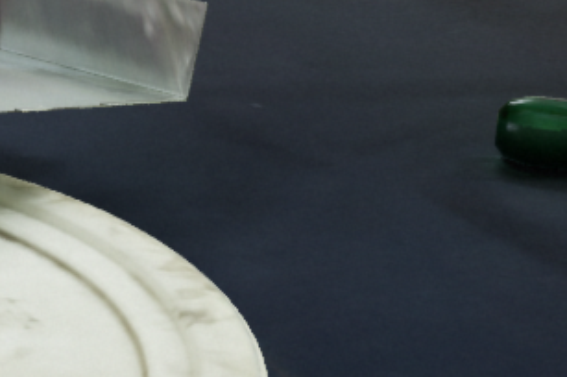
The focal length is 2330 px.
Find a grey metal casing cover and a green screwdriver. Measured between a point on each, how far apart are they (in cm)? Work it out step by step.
Grey metal casing cover: pixel (69, 30), depth ≈ 95.7 cm
Green screwdriver: pixel (560, 133), depth ≈ 100.8 cm
Offset in the image plane ≈ 21.8 cm
Depth offset = 100.8 - 95.7 = 5.1 cm
Straight-line distance = √(offset in the image plane² + depth offset²) = √(21.8² + 5.1²) = 22.4 cm
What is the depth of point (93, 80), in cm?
93.3
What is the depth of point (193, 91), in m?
1.130
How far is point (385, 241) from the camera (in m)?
0.941
